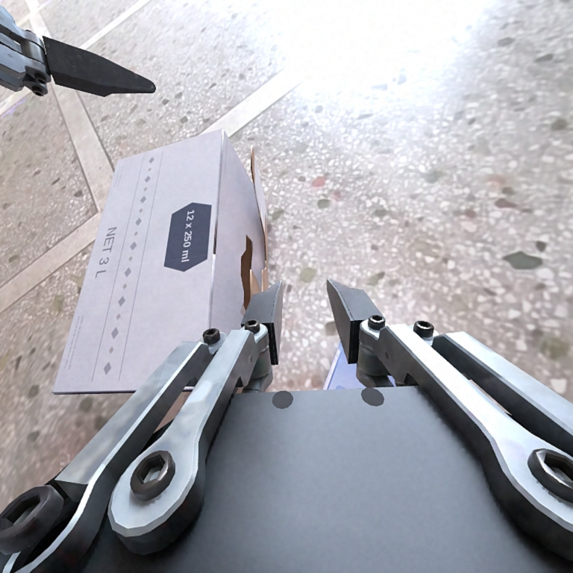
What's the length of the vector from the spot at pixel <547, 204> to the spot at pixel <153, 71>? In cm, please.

~103.7cm.

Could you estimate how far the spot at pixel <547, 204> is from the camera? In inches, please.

~11.3in.

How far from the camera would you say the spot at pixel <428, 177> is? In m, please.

~0.340m.

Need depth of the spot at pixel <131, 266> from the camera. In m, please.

~0.215m.

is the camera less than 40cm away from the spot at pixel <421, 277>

Yes.

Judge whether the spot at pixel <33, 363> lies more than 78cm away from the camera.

No.

